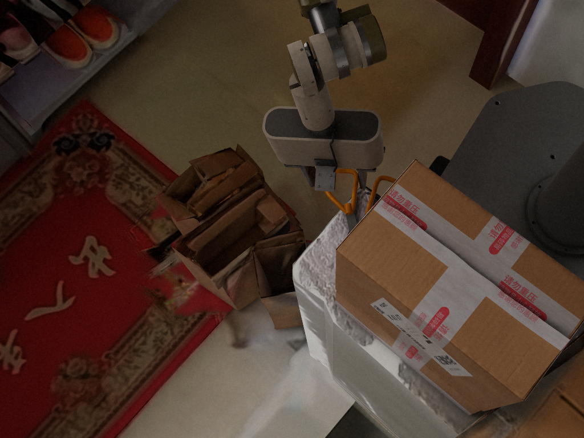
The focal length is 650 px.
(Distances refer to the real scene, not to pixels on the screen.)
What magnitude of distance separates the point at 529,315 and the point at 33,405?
148.6 cm

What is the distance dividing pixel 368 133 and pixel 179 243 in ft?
2.631

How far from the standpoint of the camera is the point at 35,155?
6.508ft

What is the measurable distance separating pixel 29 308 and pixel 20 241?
0.206 meters

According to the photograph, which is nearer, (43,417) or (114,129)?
(43,417)

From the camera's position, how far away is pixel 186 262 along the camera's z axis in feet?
5.137

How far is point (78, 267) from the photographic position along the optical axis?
1868 mm

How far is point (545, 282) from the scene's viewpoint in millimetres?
683

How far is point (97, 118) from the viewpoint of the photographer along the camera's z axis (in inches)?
79.93

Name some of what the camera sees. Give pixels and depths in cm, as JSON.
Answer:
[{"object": "yellow handled scissors", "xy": [352, 221], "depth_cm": 97.8}, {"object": "brown taped cardboard box", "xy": [443, 244], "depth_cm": 70.3}]

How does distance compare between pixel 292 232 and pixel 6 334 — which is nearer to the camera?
pixel 292 232

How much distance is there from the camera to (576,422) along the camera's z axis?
2.643 feet

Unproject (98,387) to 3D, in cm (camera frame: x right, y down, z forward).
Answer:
(-52.1, 45.5, 175.0)

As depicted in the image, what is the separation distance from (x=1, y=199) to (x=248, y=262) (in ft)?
2.986

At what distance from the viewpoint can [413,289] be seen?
686 millimetres

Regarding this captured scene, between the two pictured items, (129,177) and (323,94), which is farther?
(129,177)

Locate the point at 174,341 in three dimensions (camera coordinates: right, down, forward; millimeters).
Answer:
(-323, 337, 1780)

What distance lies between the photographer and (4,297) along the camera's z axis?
185.0 centimetres
